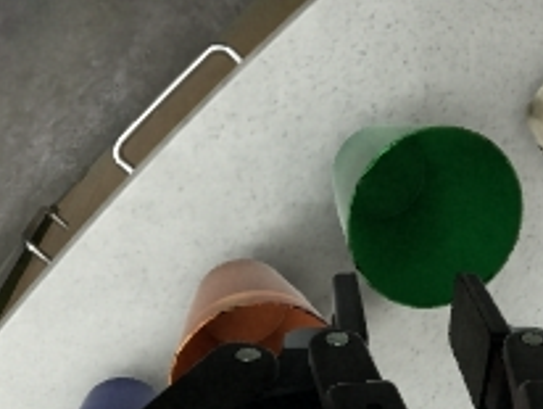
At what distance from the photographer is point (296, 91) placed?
1.024ft

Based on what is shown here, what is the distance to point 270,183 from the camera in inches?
12.74

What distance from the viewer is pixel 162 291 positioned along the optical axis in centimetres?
33.2

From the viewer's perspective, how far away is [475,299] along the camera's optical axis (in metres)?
0.149

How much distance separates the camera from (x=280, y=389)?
0.392 feet

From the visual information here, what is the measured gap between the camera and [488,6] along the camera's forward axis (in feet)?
1.025

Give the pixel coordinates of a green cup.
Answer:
[404, 241]

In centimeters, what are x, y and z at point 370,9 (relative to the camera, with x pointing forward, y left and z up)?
(30.5, -4.8, 9.8)

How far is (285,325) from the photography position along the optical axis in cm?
33.7

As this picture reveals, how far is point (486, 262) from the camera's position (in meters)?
0.270

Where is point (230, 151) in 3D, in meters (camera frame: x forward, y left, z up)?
(0.316, 0.020, 0.026)

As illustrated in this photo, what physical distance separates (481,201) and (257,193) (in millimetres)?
112
